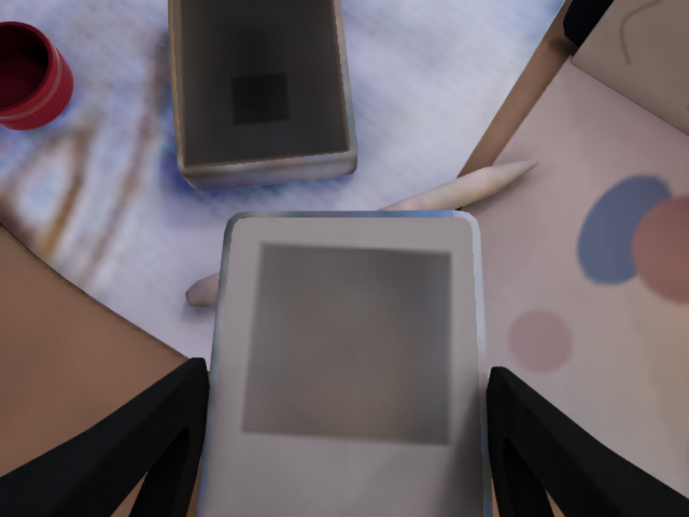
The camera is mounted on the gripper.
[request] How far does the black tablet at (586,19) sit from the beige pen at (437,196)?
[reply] approx. 99 millimeters
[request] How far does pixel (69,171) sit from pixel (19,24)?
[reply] approx. 62 millimeters
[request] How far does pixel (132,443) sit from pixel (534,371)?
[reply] approx. 147 millimeters
